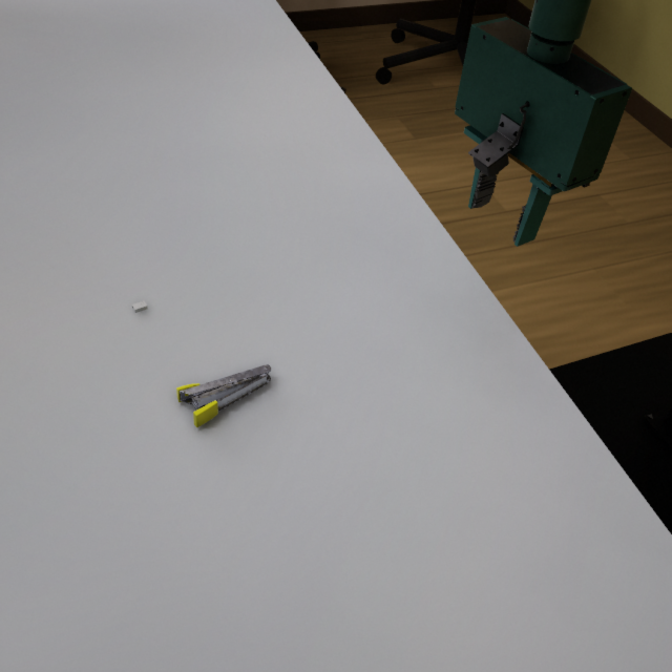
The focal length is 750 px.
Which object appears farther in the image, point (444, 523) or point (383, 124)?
point (383, 124)

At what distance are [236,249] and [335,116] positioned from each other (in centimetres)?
34.1

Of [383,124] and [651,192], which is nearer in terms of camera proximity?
[651,192]

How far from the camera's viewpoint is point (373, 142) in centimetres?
105.7

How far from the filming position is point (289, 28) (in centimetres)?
130.0

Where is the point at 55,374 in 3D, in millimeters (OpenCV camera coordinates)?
(-268, 37, 717)

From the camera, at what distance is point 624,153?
2.538m

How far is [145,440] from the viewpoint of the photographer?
2.202ft

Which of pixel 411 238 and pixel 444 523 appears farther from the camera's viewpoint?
pixel 411 238

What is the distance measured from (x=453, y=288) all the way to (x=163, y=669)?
19.64 inches

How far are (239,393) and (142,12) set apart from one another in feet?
2.926

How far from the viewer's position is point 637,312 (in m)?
1.970

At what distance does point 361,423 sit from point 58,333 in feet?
1.047

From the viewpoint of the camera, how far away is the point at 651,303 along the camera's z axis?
1.998m

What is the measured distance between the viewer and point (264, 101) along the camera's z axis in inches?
43.93

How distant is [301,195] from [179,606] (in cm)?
54.8

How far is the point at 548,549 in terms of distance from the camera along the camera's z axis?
62.4 centimetres

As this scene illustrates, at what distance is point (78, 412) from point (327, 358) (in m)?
0.242

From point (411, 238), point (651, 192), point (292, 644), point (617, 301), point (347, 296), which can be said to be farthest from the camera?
point (651, 192)

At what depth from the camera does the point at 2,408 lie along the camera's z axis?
2.244 ft

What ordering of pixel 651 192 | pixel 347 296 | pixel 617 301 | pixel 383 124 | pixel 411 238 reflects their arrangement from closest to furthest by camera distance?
pixel 347 296
pixel 411 238
pixel 617 301
pixel 651 192
pixel 383 124

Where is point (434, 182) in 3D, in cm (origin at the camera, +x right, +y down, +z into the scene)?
(30.5, -47.7, 233.1)

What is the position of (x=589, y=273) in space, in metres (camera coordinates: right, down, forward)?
(0.699, -0.172, 2.070)
